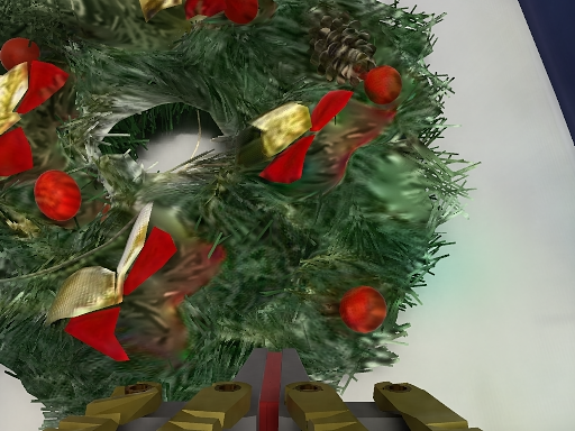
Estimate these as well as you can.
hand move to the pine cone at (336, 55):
Right: 1.3 inches, up: 6.2 inches, forward: 5.2 inches.
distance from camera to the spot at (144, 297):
10.8 inches.
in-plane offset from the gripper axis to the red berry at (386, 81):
Right: 2.5 inches, up: 5.6 inches.
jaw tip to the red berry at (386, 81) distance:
7.9 inches.
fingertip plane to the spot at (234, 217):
4.2 inches.
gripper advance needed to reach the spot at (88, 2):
5.7 inches.
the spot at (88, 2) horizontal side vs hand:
Left.
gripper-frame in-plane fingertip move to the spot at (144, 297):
Left: 2.8 inches, up: 0.7 inches.
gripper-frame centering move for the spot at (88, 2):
Left: 4.7 inches, up: 7.7 inches.
